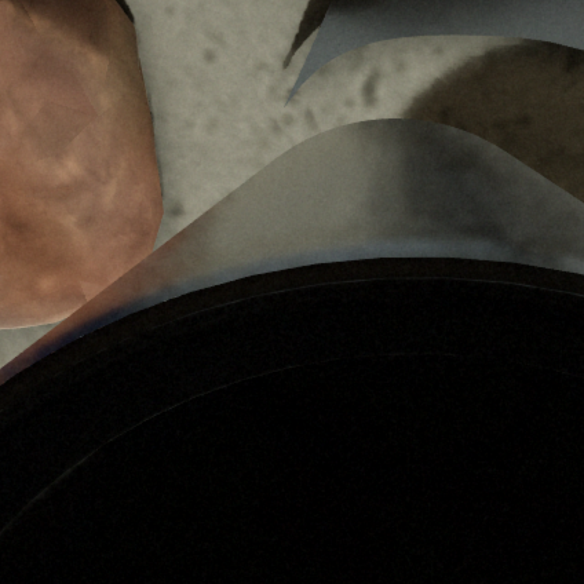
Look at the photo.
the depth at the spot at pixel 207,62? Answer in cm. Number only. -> 38.7
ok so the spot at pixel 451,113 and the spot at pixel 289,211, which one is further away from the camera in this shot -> spot at pixel 451,113
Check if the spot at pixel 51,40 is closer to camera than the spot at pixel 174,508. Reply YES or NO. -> NO
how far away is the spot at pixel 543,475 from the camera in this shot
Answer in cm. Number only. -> 22.8
